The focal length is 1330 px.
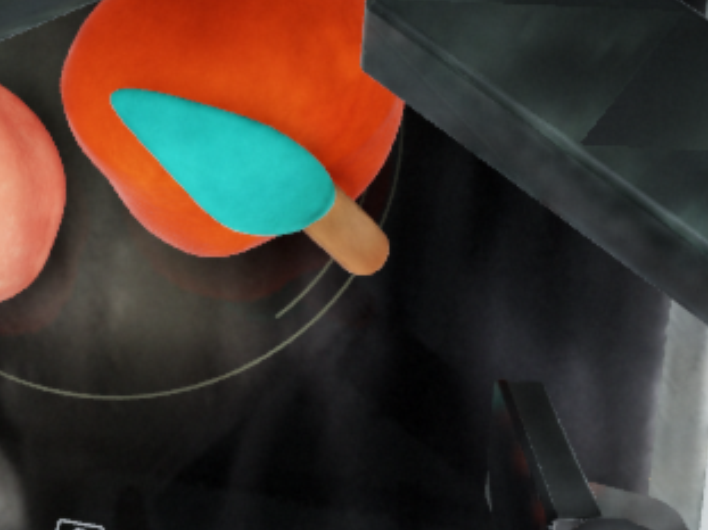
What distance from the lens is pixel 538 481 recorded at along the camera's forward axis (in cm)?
17.4

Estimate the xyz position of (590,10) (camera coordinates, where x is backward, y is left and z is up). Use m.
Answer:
(-0.169, -0.030, 0.032)

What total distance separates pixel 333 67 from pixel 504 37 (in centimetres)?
10.7

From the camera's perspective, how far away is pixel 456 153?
0.337 meters

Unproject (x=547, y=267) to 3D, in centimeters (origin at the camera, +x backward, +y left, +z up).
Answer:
(-33.1, -4.7, -0.1)

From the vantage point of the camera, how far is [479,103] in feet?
0.561

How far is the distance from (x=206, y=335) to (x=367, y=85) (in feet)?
0.264

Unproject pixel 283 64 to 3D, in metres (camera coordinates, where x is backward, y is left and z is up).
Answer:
(-0.265, 0.014, 0.040)

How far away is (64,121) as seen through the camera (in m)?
0.336

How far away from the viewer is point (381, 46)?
0.581 feet

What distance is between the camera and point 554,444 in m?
0.183

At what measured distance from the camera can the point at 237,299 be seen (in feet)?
1.074

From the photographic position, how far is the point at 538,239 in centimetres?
33.3

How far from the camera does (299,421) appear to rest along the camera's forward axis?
321 millimetres
